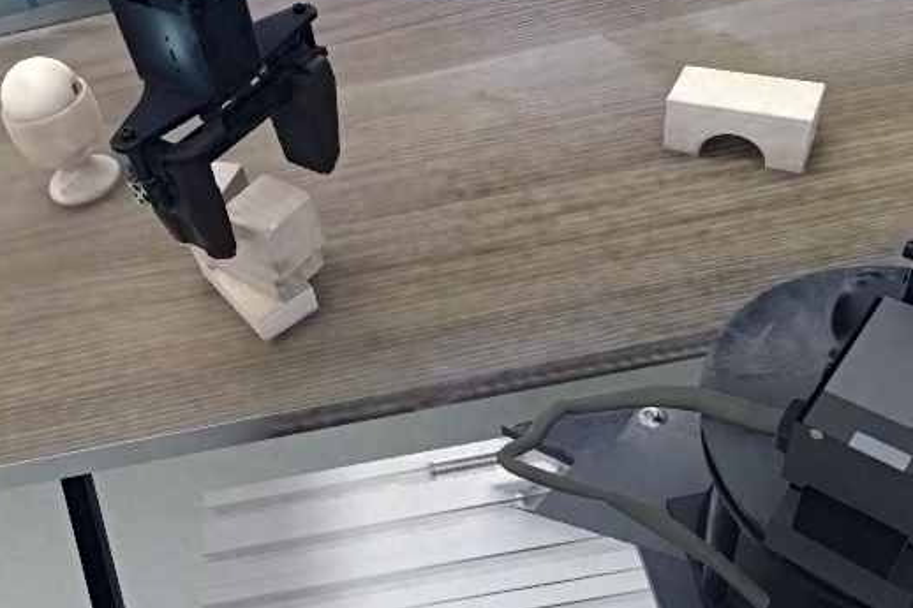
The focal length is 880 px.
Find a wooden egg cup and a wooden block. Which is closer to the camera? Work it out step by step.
Wooden egg cup: pixel (50, 148), depth ≈ 46.5 cm
Wooden block: pixel (289, 212), depth ≈ 36.3 cm
Compare the depths: 36.3 < 46.5
Closer: wooden block
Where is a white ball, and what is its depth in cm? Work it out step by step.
Location: (44, 87)
Edges: (3, 105), (72, 71)
Size in pixels = √((72 − 3)² + (105 − 71)²) = 77 px
True size ≈ 3.9 cm
Distance from the camera = focal length × true size ÷ size in pixels = 880 × 3.9 ÷ 77 = 44.6 cm
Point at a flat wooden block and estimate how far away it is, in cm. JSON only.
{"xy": [265, 309], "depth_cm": 38.7}
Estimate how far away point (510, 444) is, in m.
0.216
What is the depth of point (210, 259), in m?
0.409
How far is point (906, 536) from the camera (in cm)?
15.8
